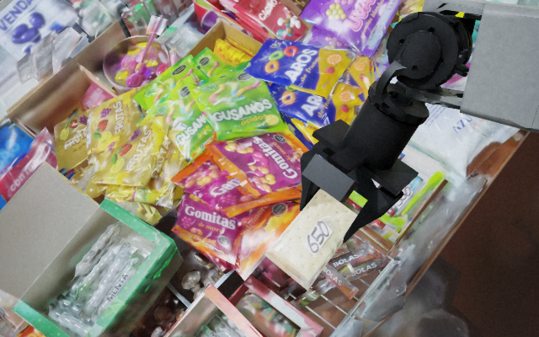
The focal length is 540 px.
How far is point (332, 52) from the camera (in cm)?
85.1
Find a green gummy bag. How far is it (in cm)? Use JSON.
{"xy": [206, 65], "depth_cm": 83.7}
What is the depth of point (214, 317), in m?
0.708
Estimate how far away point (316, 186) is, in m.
0.600
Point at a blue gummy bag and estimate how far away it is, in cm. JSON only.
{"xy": [288, 56], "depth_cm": 85.1}
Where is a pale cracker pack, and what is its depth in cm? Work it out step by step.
Position in the image: (324, 218)
Opposite edges: (292, 222), (334, 254)
Size in pixels = sqrt((334 - 292)^2 + (254 - 222)^2) = 53 px
Actual size: about 5.7 cm
Depth = focal length * actual size / size in pixels = 540 * 5.7 / 53 = 58.1 cm
